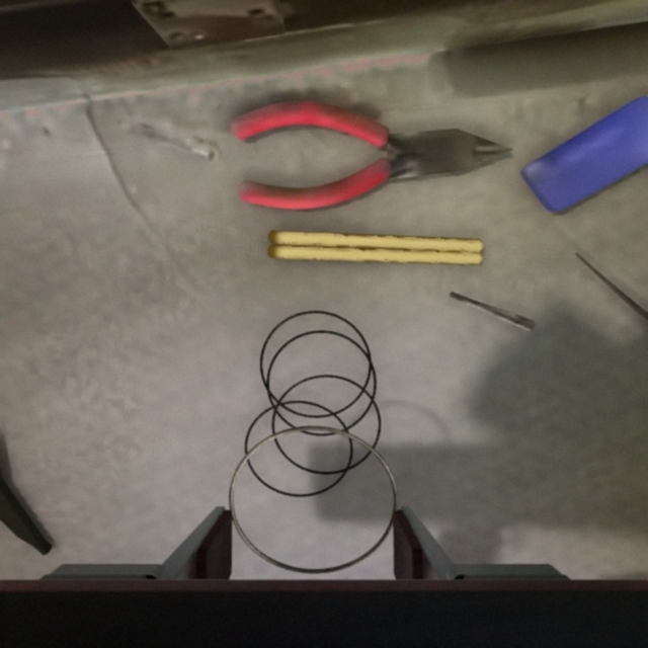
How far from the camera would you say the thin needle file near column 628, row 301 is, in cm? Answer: 26.4cm
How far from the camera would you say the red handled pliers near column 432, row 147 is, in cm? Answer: 24.7cm
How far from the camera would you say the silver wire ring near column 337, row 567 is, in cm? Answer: 19.3cm
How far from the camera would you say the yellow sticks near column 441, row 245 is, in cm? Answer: 25.6cm
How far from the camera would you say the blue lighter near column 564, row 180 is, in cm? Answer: 24.6cm
